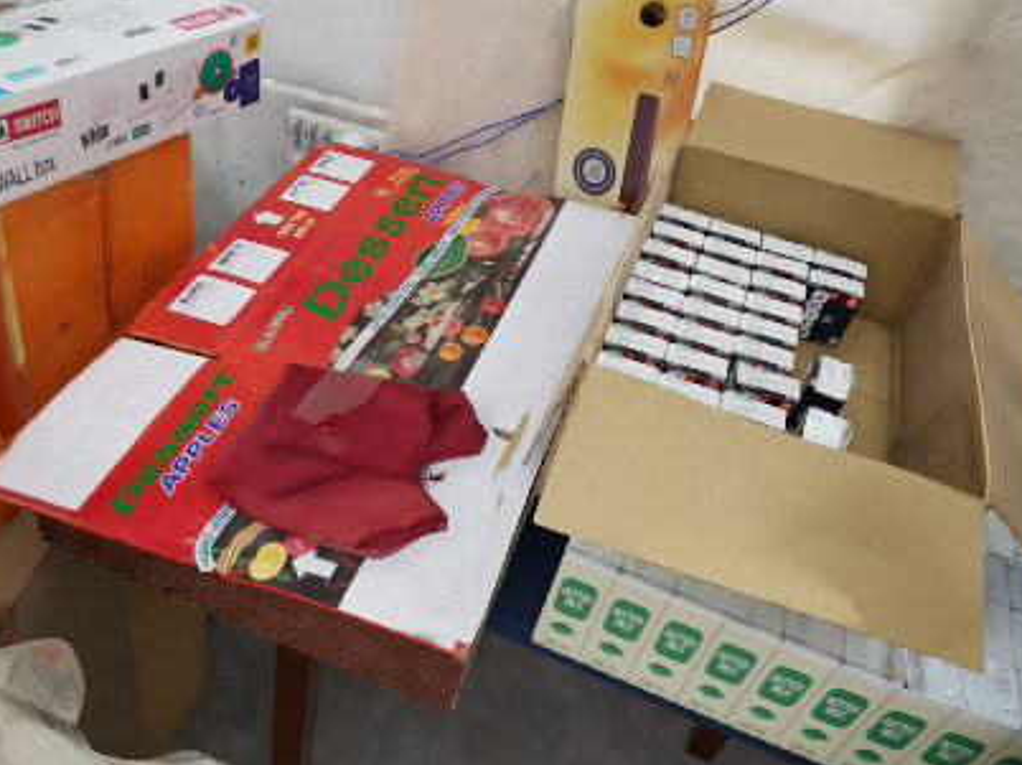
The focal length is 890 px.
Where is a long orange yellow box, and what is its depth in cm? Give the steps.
Position in the image: (624, 16)
Edge pixels: (567, 66), (696, 87)
Size in the image = √((696 - 567)² + (87 - 66)²) = 131 px
Physical size ≈ 13.7 cm
Depth = focal length × physical size / size in the image = 890 × 13.7 / 131 = 93.1 cm
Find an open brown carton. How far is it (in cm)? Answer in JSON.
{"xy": [832, 547], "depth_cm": 51.8}
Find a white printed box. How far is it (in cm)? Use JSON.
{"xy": [85, 82], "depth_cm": 69.7}
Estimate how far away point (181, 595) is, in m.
0.703
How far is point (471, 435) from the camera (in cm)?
70.4
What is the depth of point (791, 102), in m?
0.934
